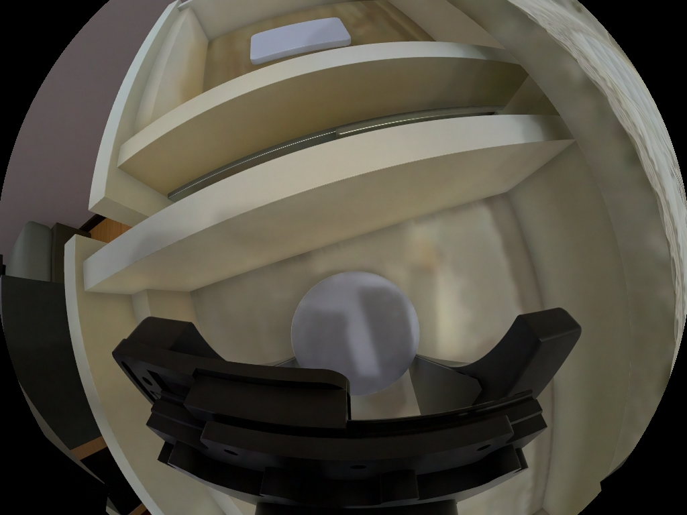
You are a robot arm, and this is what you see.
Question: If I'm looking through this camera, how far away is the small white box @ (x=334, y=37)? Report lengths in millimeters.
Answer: about 185 mm

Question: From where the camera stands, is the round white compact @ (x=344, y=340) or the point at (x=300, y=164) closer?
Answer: the point at (x=300, y=164)

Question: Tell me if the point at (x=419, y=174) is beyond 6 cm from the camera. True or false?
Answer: true

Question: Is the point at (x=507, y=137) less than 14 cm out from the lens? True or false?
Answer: true

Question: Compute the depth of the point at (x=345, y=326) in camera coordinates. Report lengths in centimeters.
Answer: about 13.3 cm

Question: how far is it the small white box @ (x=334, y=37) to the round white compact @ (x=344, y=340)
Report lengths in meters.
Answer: about 0.293 m

